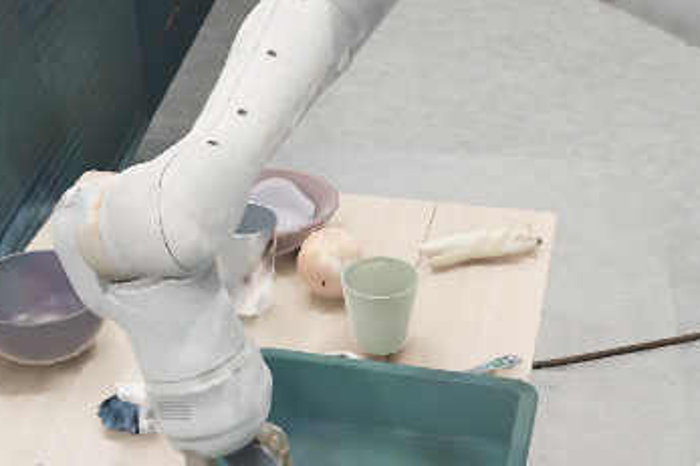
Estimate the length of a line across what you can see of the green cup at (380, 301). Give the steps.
Real span: about 10.3 cm
Endpoints: (380, 256), (380, 355)
Span in the image = 355 - 256 = 99 px
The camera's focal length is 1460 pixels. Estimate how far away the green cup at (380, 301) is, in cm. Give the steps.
Depth = focal length * real span / span in the image = 1460 * 10.3 / 99 = 151.9 cm
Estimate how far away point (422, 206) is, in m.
1.74
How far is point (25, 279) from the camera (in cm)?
151.6
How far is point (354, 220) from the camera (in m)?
1.71
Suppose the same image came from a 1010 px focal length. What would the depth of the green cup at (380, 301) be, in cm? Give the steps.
Depth = focal length * real span / span in the image = 1010 * 10.3 / 99 = 105.1 cm
